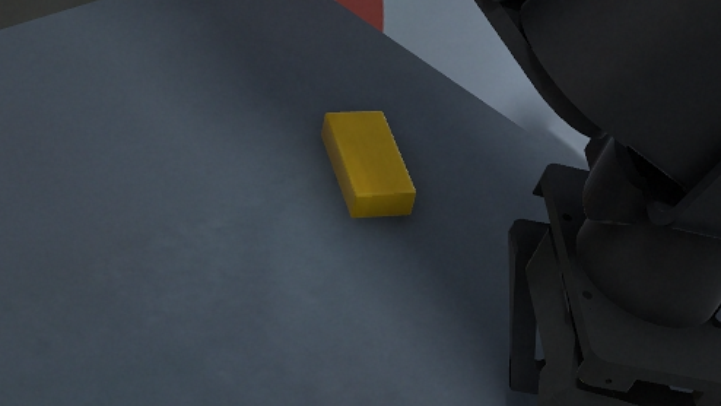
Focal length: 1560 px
Prompt: camera to point (556, 335) distance pls
In centimeters, please. Leave out the unit.
Response: 55.9

Prompt: camera to the golden yellow block located at (356, 140) distance pls
In centimeters, please. Leave out the unit.
Response: 75.6

Prompt: camera to point (641, 92) distance pls
In centimeters, please. Leave out the unit.
Response: 47.7

Prompt: camera to point (717, 323) distance pls
In centimeters, please. Leave out the unit.
Response: 55.9

Prompt: camera to point (699, 244) distance pls
In centimeters, please. Leave out the unit.
Response: 52.5

Prompt: camera to point (558, 232) distance pls
In centimeters, please. Leave out the unit.
Response: 57.3

Prompt: For my depth test, please say which of point (637, 175) and point (393, 208) is the farther object.
Response: point (393, 208)

